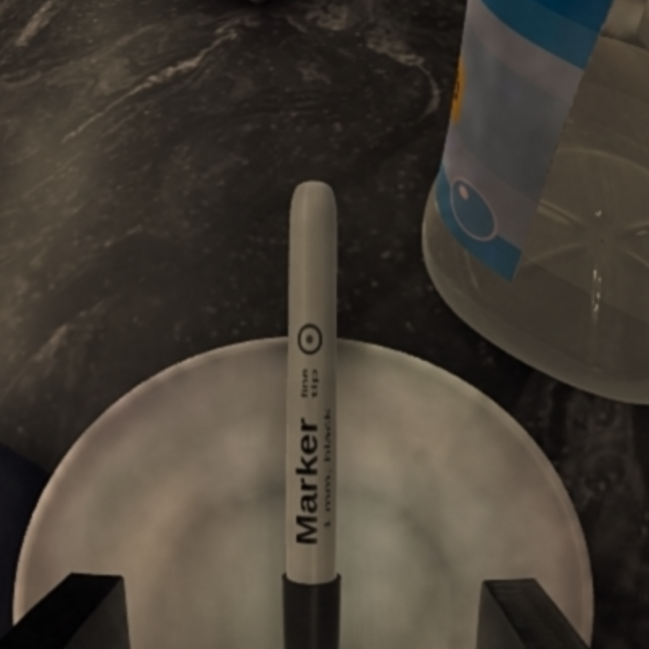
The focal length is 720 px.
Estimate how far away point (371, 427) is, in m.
0.176
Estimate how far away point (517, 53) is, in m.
0.136
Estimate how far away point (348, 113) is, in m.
0.272
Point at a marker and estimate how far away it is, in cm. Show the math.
Pixel: (319, 564)
Edge pixels: (311, 181), (311, 584)
Apparent size = 584 - 181 = 403 px
Physical size ≈ 8.6 cm
Depth = focal length · physical size / apparent size = 720 · 8.6 / 403 = 15.4 cm
